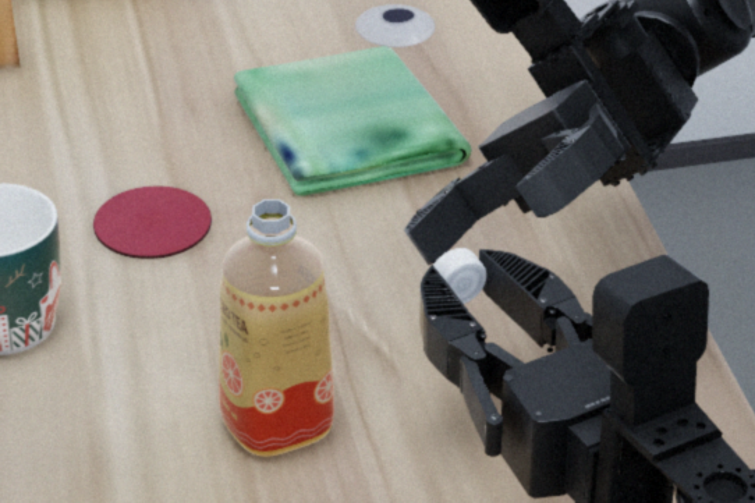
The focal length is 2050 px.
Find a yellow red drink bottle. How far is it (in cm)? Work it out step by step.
Position in the image: (291, 385)
Endpoints: (220, 328), (330, 328)
Size in pixels = 330 - 220 = 110 px
Physical size ≈ 7.5 cm
Depth = focal length * physical size / size in pixels = 2050 * 7.5 / 110 = 139.8 cm
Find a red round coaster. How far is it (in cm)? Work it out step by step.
Position in the image: (146, 223)
Endpoints: (93, 222), (211, 222)
Size in pixels = 211 - 93 = 118 px
Physical size ≈ 9.2 cm
Depth = focal length * physical size / size in pixels = 2050 * 9.2 / 118 = 159.8 cm
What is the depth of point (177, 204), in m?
1.627
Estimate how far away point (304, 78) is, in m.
1.737
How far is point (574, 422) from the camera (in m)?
1.018
